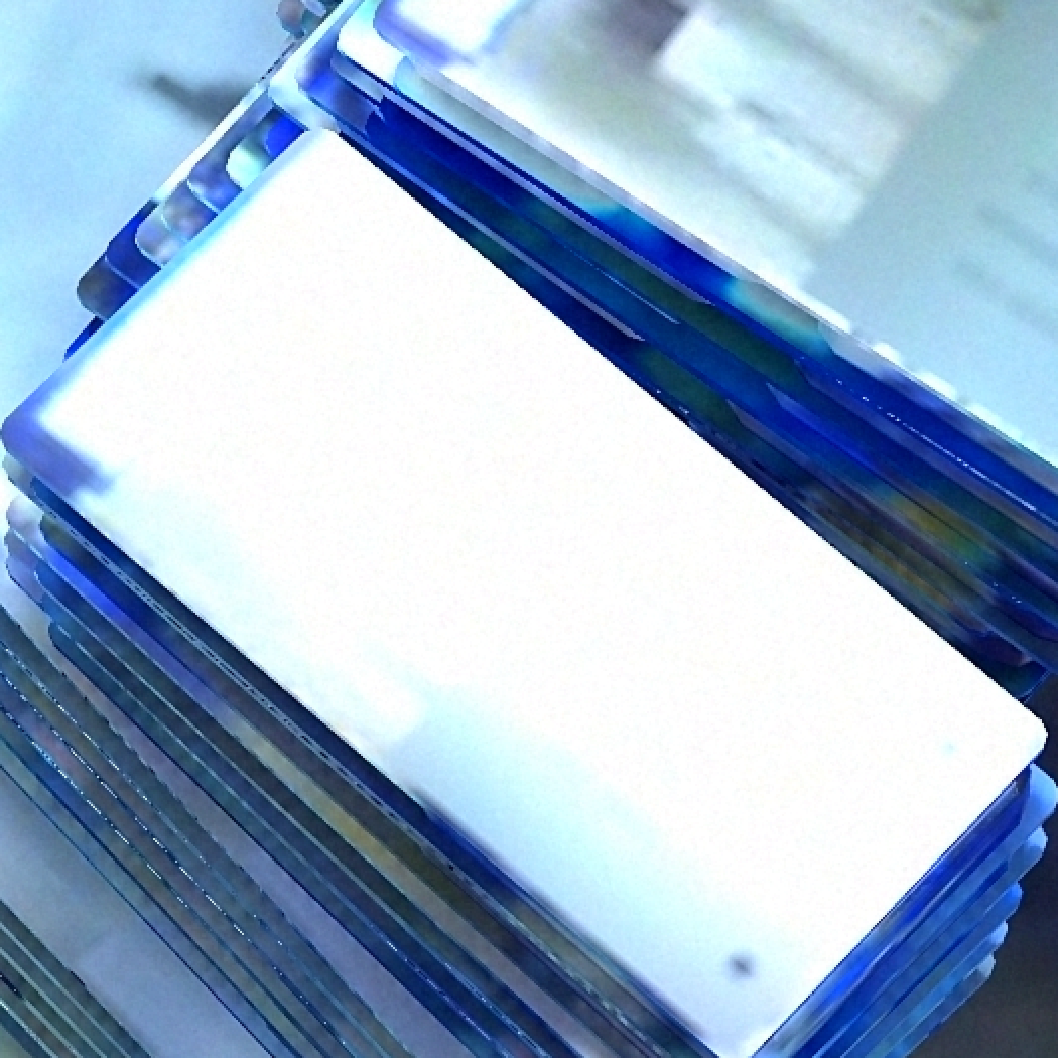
(1) Looking at the flat rectangular pack seen at (428, 561), how wide is it (centimetres)?
Solution: approximately 6.8 cm
(2) How much does the flat rectangular pack seen at (428, 561) measure along its longest side (centimetres)?
Solution: approximately 14.2 cm
(3) How far away does the flat rectangular pack seen at (428, 561) sit from the point where this was shot (centimetres)?
Solution: approximately 89.0 cm
